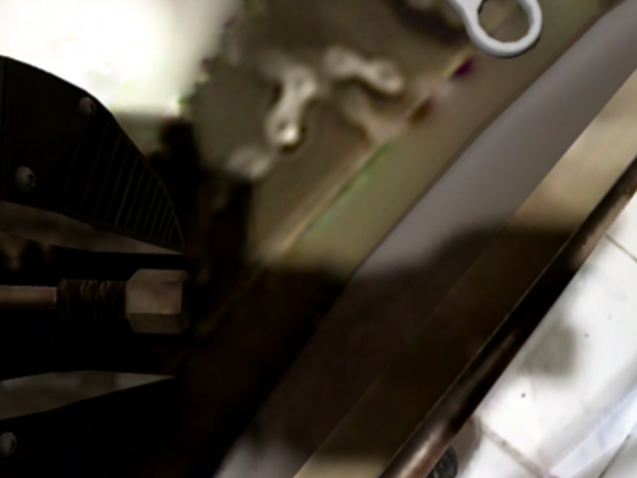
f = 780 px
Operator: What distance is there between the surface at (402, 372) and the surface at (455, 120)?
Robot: Somewhere around 10.7 cm.
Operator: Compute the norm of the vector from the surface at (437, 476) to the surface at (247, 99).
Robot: Best guess: 32.1 cm.
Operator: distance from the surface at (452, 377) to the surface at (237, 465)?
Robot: I'd say 6.2 cm.
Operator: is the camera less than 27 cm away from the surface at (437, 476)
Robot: no
